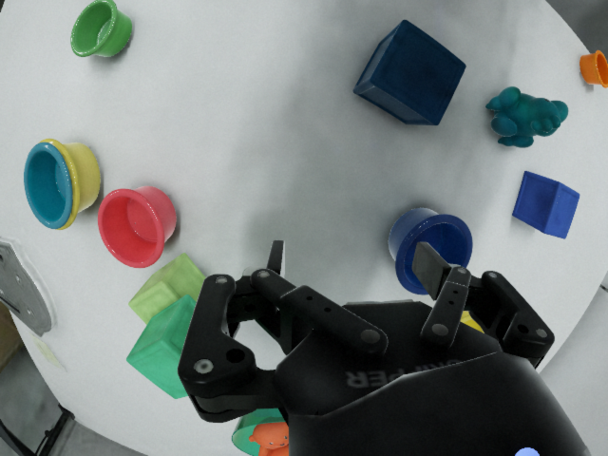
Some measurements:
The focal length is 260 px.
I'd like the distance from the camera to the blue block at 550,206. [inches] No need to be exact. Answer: The depth is 7 in.
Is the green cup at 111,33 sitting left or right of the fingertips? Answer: The green cup at 111,33? left.
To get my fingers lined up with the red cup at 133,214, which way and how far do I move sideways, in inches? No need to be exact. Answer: Looks like 7 in to the left.
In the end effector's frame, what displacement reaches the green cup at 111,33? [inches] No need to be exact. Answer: Shift 7 in to the left, 7 in up and 1 in forward.
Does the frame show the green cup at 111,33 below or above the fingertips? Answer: In the frame, the green cup at 111,33 is above the fingertips.
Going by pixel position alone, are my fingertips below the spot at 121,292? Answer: No.
